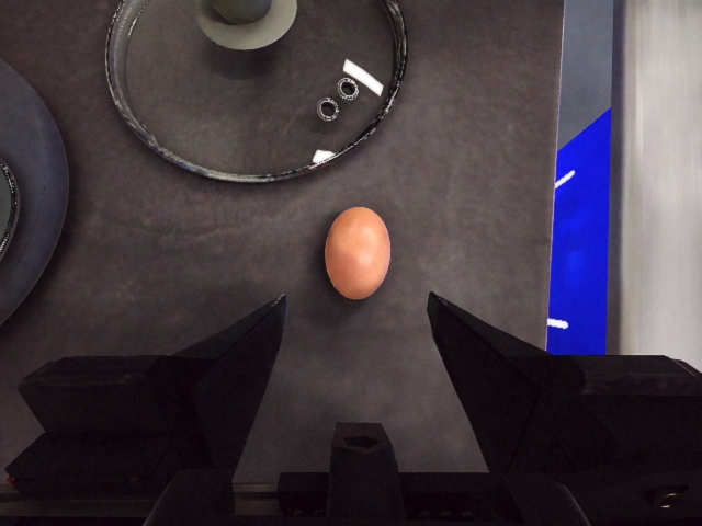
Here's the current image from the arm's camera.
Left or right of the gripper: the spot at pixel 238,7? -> left
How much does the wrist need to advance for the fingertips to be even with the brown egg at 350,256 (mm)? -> 25
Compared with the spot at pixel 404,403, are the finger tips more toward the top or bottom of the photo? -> Top
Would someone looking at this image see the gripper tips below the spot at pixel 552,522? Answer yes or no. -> No
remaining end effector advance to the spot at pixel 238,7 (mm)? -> 103
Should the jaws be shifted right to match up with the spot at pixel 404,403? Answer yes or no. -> Yes
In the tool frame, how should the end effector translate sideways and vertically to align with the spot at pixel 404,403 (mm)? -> 33 to the right, 84 down
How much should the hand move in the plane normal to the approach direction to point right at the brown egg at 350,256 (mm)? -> 3 to the left, 15 up
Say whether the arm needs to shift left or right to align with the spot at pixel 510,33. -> right
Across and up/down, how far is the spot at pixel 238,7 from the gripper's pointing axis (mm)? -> 74 to the left, 154 up
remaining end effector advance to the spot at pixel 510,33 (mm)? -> 173
